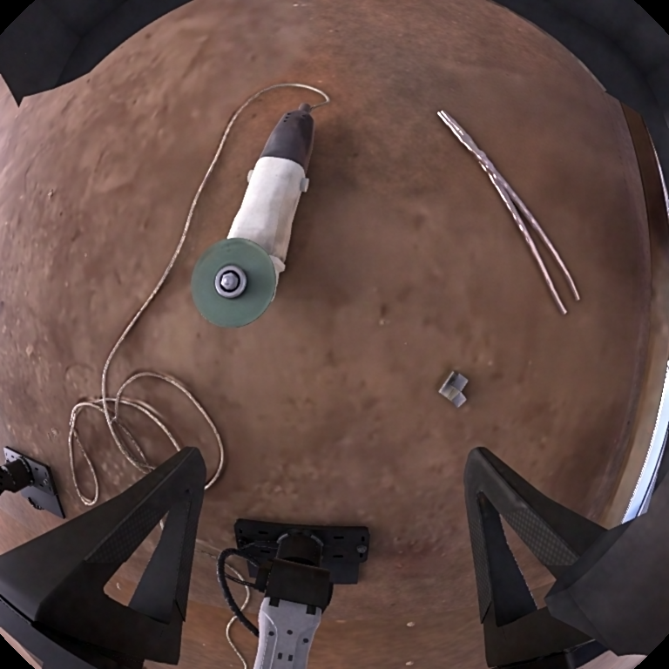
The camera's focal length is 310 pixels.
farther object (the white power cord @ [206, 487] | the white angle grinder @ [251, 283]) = The white power cord
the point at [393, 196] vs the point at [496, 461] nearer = The point at [496, 461]
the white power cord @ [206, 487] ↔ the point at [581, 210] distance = 0.738 m
